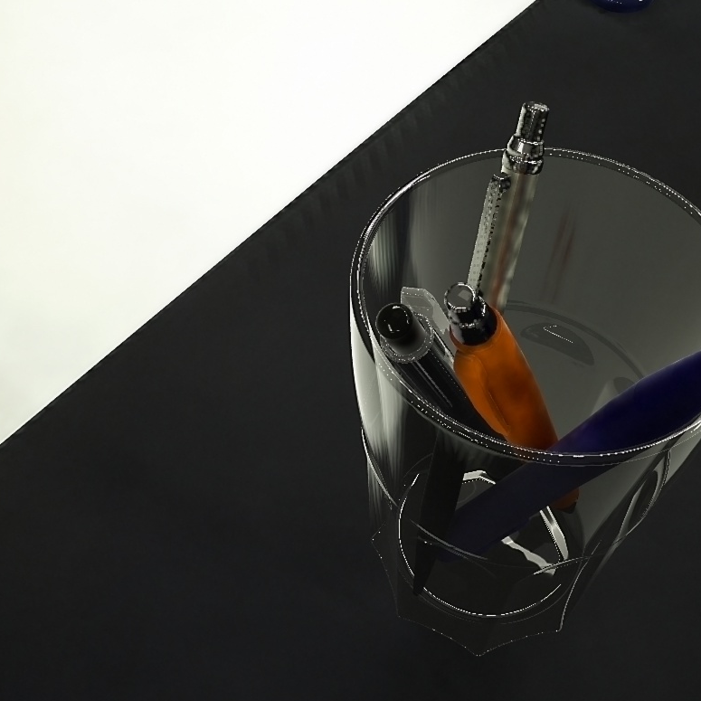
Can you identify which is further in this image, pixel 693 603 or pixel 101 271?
pixel 101 271

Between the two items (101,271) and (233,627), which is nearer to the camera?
(233,627)

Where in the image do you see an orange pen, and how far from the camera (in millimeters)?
[511,412], 217 millimeters

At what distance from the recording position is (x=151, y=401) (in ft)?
1.09

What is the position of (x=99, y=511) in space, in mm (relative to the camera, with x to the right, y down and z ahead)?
(-73, 47, 314)

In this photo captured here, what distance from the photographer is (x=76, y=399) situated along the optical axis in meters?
0.34

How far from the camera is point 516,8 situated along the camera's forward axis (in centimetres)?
42.8

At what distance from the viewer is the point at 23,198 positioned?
0.38 metres

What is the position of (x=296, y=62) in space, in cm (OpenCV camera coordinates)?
(-2.1, -11.1, 41.4)

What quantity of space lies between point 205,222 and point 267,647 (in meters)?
0.15

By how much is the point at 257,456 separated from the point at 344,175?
11.4 cm

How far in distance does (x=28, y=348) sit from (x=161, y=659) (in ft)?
0.38

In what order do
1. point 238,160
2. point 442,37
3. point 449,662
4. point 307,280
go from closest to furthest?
point 449,662
point 307,280
point 238,160
point 442,37

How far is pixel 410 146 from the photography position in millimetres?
387

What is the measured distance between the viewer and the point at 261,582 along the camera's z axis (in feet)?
0.98

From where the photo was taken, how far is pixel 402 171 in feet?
1.25

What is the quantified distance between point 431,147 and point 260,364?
10.7cm

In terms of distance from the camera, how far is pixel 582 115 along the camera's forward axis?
1.291ft
